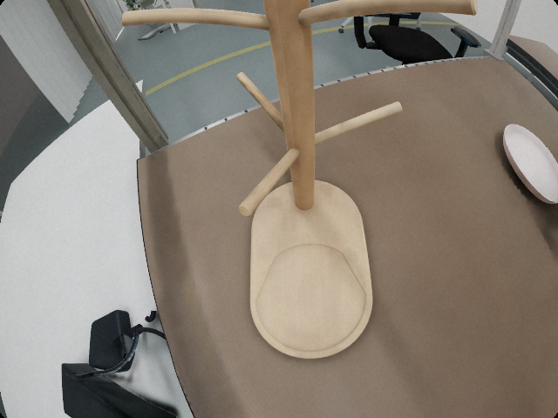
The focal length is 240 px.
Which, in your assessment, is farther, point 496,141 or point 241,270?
point 496,141

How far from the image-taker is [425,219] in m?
0.27

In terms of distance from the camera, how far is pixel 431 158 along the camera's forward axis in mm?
312

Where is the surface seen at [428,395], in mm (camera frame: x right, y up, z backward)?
(172, -215, -175)

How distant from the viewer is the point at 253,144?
361 millimetres

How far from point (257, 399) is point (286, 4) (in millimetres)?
332

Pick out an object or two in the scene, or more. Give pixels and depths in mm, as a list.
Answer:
- plate [527, 147]: 281 mm
- wooden mug tree [329, 301]: 240 mm

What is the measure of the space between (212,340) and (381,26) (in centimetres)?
178.2

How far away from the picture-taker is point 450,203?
0.908ft

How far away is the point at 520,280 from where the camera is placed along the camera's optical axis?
0.675 feet

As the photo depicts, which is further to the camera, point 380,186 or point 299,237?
point 380,186

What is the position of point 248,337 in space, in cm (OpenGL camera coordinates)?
(-3.5, -14.4, -23.8)

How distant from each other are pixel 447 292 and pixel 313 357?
0.18 m

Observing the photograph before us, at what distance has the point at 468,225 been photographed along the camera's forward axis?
0.26 m

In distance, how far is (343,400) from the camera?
19.2cm

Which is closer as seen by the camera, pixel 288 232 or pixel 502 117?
pixel 288 232

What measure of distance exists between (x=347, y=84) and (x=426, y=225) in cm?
30.7

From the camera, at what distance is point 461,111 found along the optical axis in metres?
0.35
